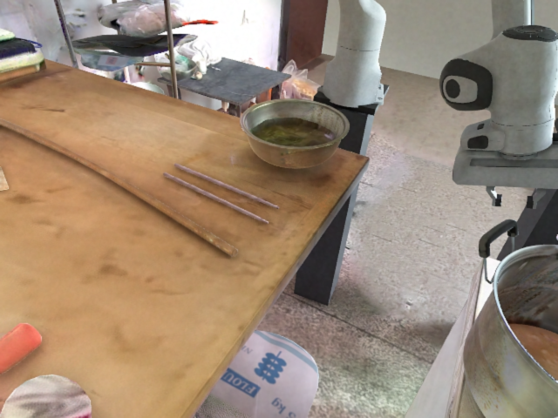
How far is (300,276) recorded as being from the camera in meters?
1.47

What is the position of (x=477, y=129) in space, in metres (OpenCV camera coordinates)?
(0.337, -0.136, 0.665)

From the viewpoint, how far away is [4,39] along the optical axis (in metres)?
1.11

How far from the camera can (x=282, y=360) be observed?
116.9cm

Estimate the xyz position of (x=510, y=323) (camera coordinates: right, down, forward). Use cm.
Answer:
(39.6, 19.6, 66.9)

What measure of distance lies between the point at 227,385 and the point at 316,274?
0.51 m

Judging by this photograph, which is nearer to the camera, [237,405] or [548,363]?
[548,363]

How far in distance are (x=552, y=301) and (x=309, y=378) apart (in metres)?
0.72

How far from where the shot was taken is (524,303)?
2.154 feet

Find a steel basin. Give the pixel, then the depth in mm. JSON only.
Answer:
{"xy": [299, 127], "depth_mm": 906}

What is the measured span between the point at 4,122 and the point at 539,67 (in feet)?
3.37

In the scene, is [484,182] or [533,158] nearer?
[533,158]

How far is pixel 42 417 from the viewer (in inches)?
14.23

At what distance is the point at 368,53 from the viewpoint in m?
0.97

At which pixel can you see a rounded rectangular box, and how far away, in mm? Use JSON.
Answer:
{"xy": [23, 50], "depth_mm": 1107}

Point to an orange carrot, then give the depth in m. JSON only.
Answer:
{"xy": [25, 342], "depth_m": 0.438}

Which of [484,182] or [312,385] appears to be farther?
[312,385]

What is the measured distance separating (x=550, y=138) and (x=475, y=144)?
0.10 m

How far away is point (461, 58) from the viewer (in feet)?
2.10

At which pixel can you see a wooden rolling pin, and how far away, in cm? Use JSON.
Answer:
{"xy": [172, 214], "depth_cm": 65.5}

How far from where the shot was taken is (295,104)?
89.9 centimetres
